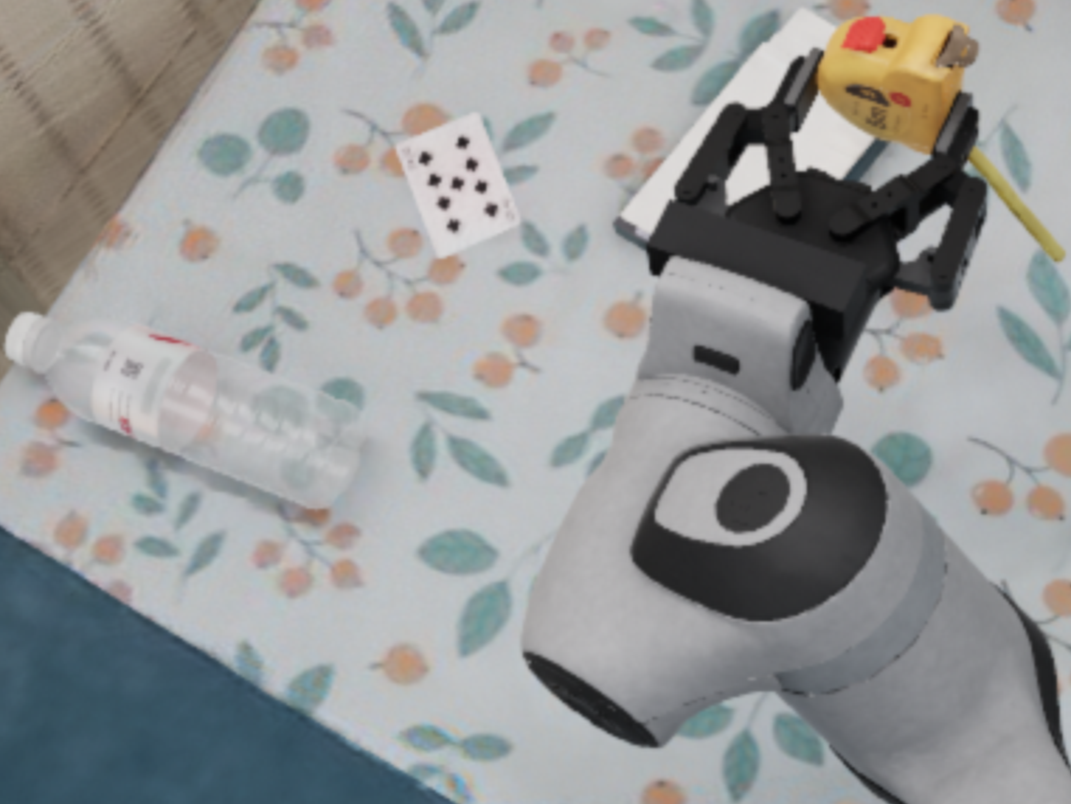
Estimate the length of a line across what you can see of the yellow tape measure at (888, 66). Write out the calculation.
Actual size ≈ 6.5 cm
Edge pixels: (829, 39), (955, 97)
Apparent size = √((955 - 829)² + (97 - 39)²) = 139 px
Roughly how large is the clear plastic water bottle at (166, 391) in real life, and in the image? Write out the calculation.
Actual size ≈ 21.5 cm
Edge pixels: (25, 335), (357, 466)
Apparent size = √((357 - 25)² + (466 - 335)²) = 357 px
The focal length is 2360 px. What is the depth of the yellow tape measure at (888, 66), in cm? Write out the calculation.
Depth = focal length × actual size / apparent size = 2360 × 6.5 / 139 = 110.4 cm
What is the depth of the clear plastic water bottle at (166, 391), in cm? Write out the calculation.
Depth = focal length × actual size / apparent size = 2360 × 21.5 / 357 = 142.1 cm
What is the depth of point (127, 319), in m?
1.442
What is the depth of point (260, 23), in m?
1.518
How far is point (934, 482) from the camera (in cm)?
129.1
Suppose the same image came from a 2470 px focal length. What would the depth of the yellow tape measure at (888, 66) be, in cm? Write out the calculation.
Depth = focal length × actual size / apparent size = 2470 × 6.5 / 139 = 115.5 cm
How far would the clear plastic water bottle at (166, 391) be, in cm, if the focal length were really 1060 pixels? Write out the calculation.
Depth = focal length × actual size / apparent size = 1060 × 21.5 / 357 = 63.8 cm
